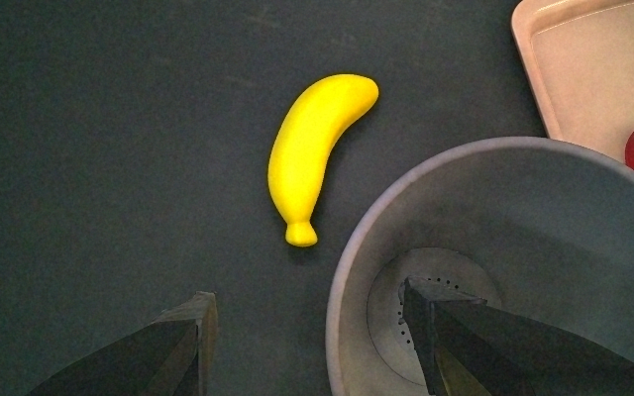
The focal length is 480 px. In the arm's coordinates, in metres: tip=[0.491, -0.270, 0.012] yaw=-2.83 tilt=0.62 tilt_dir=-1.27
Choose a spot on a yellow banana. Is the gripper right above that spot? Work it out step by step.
Yellow banana: at (302, 130)
Where the gripper would land: (305, 288)
Gap right in the image ≈ 0.002 m
Gap up in the image ≈ 0.075 m
Image right, in the arm's axes = (cos(yaw), sin(yaw)) = (cos(-2.83), sin(-2.83)) = (-0.952, -0.307)
Image up, in the arm's axes = (-sin(yaw), cos(yaw)) = (0.307, -0.952)
Move = gap right · image right + gap up · image up = 0.002 · (-0.952, -0.307) + 0.075 · (0.307, -0.952) = (0.021, -0.072) m
Target = tip + move = (0.491, -0.270) + (0.021, -0.072) = (0.512, -0.342) m
Length of the move = √(0.021² + (-0.072)²) = 0.075 m
Lined up (within 0.02 m)? 0.075 ≥ 0.02, so no
